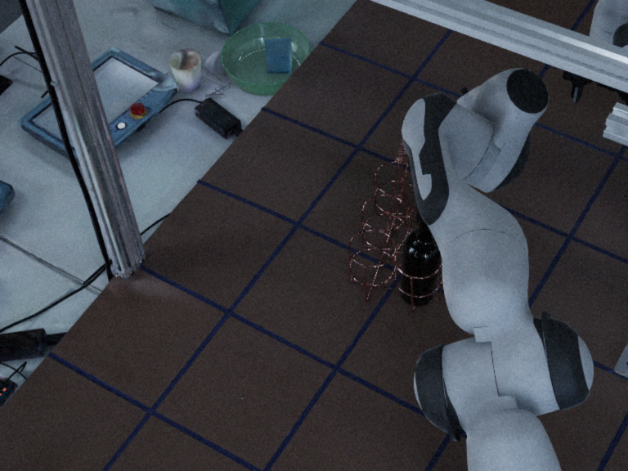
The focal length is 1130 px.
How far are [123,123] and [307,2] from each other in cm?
59.1

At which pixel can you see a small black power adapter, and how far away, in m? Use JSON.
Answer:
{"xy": [214, 111], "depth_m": 2.541}

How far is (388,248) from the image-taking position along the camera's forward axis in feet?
7.00

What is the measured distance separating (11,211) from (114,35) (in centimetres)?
56.8

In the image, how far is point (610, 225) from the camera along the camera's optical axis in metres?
2.22

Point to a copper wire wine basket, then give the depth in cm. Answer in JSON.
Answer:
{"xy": [396, 215], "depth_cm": 218.4}

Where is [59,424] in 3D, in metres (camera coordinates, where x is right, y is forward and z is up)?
(-0.453, 2.008, -0.336)

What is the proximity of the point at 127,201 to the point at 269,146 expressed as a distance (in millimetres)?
423

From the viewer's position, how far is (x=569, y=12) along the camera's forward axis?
8.524 ft

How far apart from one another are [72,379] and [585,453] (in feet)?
3.02

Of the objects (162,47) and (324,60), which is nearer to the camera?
(324,60)

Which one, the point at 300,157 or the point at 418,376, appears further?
the point at 300,157

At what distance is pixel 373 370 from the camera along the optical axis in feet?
6.70

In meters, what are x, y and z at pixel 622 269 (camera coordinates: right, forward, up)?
(0.587, 2.150, -0.065)

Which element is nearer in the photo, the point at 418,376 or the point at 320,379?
the point at 418,376

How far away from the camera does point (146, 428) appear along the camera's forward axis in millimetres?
1994

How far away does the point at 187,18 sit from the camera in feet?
9.04

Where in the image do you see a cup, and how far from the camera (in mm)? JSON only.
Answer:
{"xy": [186, 67], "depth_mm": 2628}

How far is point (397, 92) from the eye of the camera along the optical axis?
2469 millimetres

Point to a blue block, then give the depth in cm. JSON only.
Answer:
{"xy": [280, 51], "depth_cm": 260.0}

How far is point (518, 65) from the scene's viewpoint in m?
2.50
